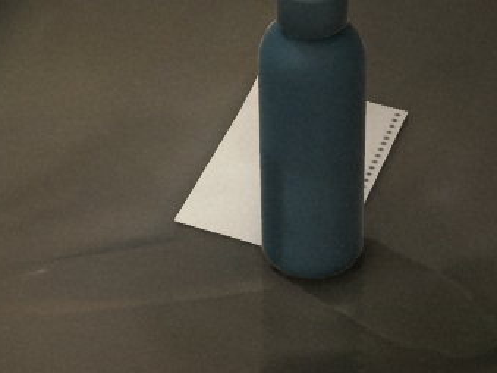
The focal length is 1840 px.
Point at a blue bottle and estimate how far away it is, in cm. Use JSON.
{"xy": [318, 194], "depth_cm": 118.8}
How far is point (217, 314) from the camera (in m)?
1.21
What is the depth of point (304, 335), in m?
1.20
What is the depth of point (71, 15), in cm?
148.9
